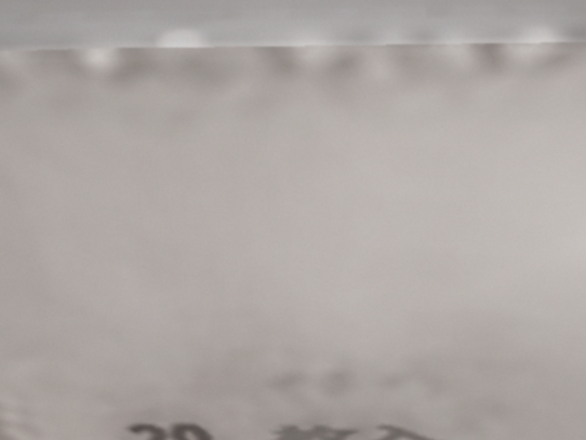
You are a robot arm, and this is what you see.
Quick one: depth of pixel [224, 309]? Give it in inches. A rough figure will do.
Approximately 3 inches

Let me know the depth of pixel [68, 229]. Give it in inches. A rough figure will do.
Approximately 3 inches

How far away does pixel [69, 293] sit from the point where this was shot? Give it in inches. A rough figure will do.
Approximately 3 inches

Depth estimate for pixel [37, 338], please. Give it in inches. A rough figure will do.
Approximately 3 inches

